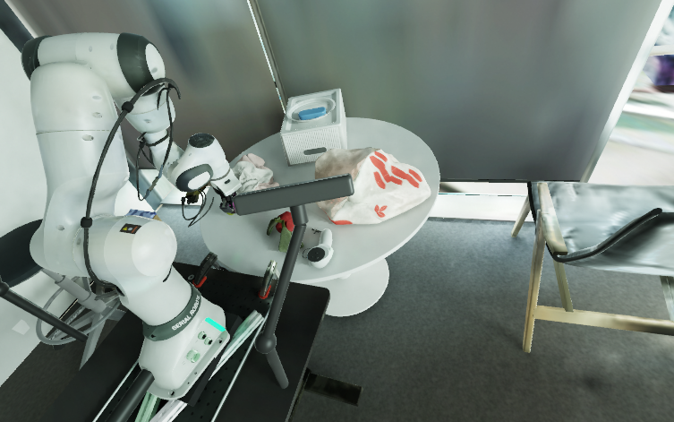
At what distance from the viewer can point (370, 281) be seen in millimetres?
1754

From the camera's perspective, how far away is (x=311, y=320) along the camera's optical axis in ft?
2.636

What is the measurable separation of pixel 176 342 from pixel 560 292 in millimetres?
1451

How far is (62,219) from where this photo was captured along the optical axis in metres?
0.503

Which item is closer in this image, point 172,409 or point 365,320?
point 172,409

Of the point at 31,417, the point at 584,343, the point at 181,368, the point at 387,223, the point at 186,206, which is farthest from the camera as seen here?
the point at 186,206

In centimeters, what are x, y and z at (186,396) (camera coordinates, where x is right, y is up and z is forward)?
(-32.2, -39.8, 66.7)

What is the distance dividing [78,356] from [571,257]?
2.481 m

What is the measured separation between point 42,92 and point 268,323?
18.77 inches

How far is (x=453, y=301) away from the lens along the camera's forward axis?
62.95 inches

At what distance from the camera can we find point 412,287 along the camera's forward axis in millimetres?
1702

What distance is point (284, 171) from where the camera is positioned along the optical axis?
1.410 meters

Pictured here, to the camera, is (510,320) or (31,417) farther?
(31,417)

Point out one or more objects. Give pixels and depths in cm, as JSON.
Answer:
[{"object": "white container", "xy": [293, 115], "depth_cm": 144.9}, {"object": "white box", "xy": [326, 129], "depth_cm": 131.2}, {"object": "hand controller", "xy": [325, 248], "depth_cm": 99.8}]

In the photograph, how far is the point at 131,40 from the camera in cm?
53.3

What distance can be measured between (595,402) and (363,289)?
1047 millimetres

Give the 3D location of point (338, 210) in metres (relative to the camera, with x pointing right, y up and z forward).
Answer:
(0.007, 0.003, 1.062)

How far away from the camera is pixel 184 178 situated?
88.6 cm
